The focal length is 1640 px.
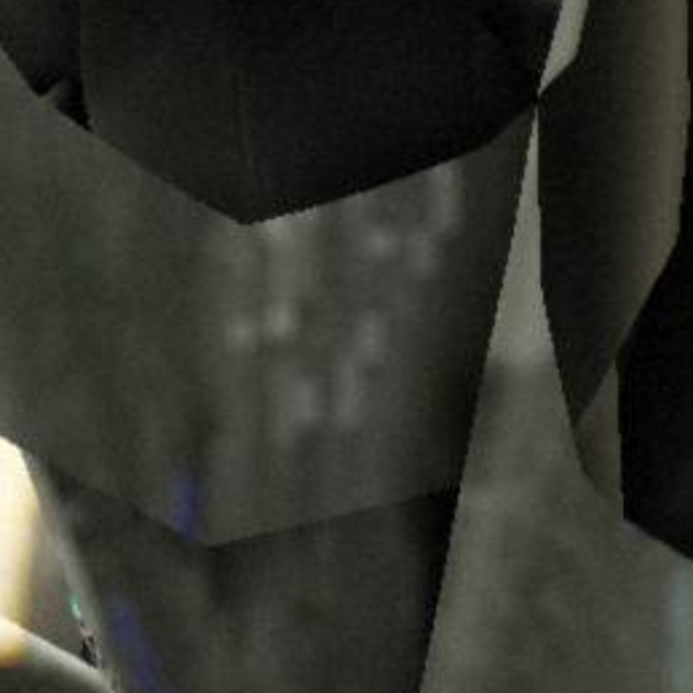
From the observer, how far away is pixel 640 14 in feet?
0.064

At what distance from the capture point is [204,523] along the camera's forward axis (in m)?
0.021

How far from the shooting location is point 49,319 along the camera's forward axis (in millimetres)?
20

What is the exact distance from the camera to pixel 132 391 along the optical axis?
0.020 meters

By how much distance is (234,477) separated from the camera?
0.82 inches

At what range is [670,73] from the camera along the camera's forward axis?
0.070 ft

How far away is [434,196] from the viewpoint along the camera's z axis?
0.018 metres

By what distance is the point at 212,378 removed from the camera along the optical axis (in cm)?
2.0
